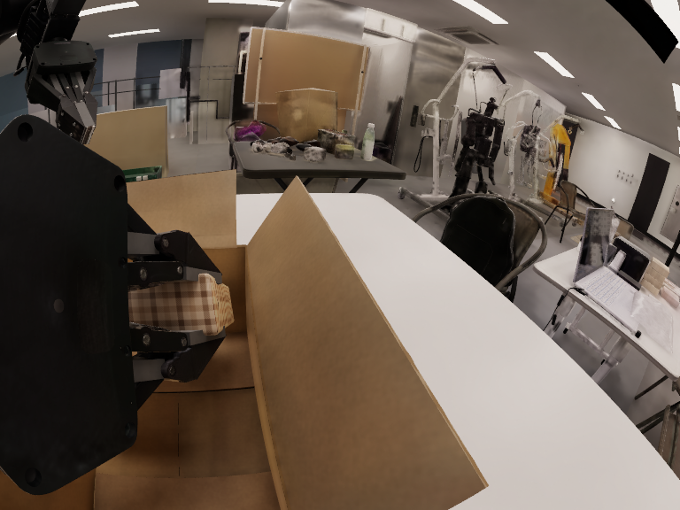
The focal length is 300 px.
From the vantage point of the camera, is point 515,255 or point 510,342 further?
point 515,255

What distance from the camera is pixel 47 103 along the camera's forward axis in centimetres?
16.5

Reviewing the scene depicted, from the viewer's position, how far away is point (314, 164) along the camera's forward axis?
1.231 meters

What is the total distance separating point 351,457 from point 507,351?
12.30 inches

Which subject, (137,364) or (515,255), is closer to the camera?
(137,364)

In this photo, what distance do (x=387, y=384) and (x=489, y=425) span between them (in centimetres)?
22.2

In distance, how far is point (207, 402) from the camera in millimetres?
205

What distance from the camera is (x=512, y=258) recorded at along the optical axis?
3.524 ft

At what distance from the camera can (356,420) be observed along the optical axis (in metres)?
0.078

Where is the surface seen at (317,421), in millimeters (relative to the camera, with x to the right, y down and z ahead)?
(-8, 57, 90)

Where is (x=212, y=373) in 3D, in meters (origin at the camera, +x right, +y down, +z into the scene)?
(-0.111, 0.104, 0.229)

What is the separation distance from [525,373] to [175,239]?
1.165 ft

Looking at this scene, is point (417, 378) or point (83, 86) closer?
point (417, 378)

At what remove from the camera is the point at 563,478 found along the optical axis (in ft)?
0.511

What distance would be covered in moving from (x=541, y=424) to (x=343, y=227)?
443mm

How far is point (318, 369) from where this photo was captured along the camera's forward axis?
0.102m

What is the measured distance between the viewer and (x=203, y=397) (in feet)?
0.680
